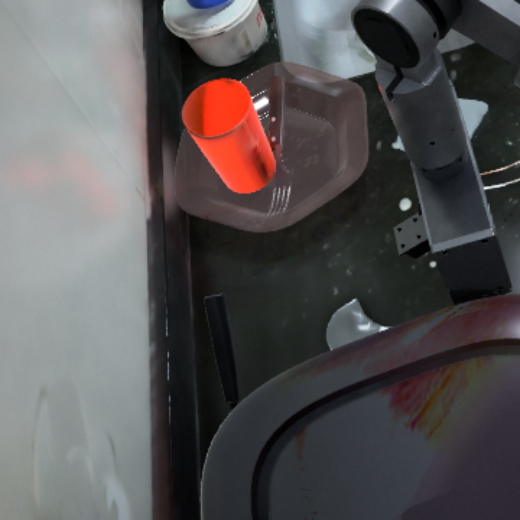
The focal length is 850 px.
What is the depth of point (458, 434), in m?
0.458
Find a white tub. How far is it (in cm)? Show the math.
Location: (228, 45)
Opposite edges: (199, 57), (265, 23)
Span in pixels = sqrt((265 - 199)**2 + (57 - 23)**2) = 74 px
Actual span ~ 9.4 cm
Distance = focal length * actual span / span in pixels = 850 * 9.4 / 74 = 108.0 cm
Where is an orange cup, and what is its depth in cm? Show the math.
Location: (233, 155)
Opposite edges: (201, 85), (267, 184)
Span in pixels = sqrt((267 - 201)**2 + (184 - 85)**2) = 119 px
Actual span ~ 12.9 cm
Distance = focal length * actual span / span in pixels = 850 * 12.9 / 119 = 92.1 cm
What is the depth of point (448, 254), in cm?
56.7
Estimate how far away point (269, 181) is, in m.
0.940
